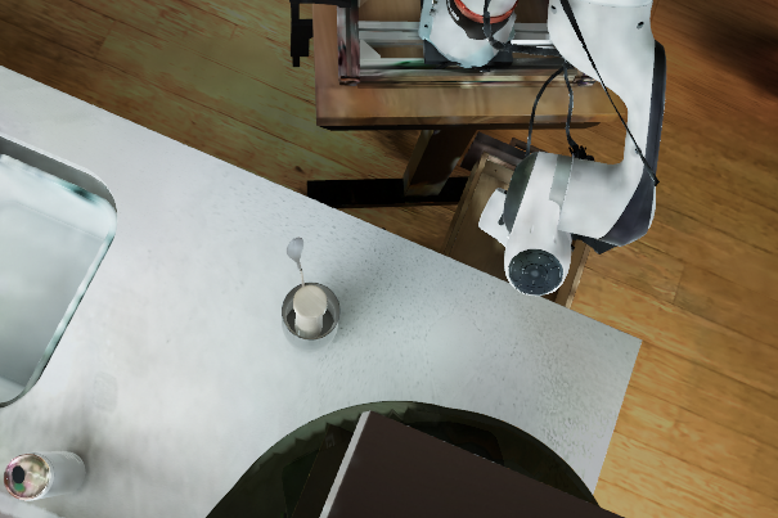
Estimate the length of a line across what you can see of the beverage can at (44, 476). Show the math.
Physical span ≈ 5.4 cm
Opposite edges: (44, 452), (45, 497)
Span in the image = √((45 − 44)² + (497 − 452)²) = 45 px
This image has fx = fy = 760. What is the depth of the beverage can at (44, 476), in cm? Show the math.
Distance from the camera = focal length × physical span ÷ span in the image = 760 × 5.4 ÷ 45 = 91.2 cm
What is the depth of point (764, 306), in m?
2.260
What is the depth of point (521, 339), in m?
1.210
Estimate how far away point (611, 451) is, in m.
2.107
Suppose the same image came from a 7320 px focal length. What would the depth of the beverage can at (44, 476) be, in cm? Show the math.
Distance from the camera = focal length × physical span ÷ span in the image = 7320 × 5.4 ÷ 45 = 878.4 cm
